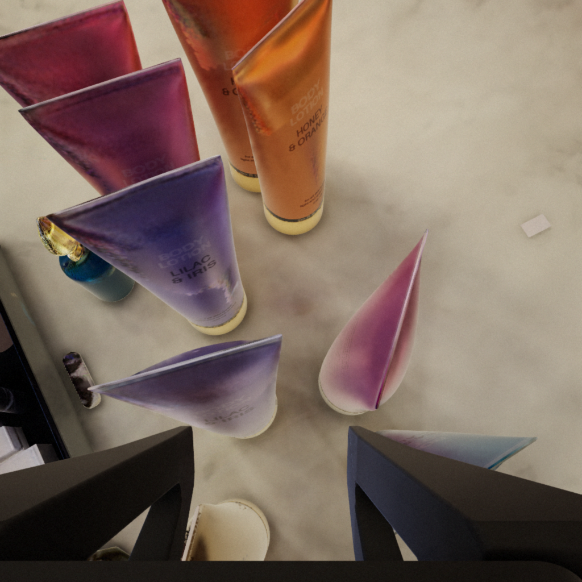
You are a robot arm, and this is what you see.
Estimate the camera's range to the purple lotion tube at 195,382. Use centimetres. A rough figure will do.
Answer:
21
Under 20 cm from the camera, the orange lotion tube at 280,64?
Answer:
No.
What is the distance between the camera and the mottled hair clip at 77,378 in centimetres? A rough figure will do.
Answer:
39
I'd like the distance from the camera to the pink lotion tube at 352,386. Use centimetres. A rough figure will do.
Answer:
23
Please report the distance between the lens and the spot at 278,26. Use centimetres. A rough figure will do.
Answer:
24
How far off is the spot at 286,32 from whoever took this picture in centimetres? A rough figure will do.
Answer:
25
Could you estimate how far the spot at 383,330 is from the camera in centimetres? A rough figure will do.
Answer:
21
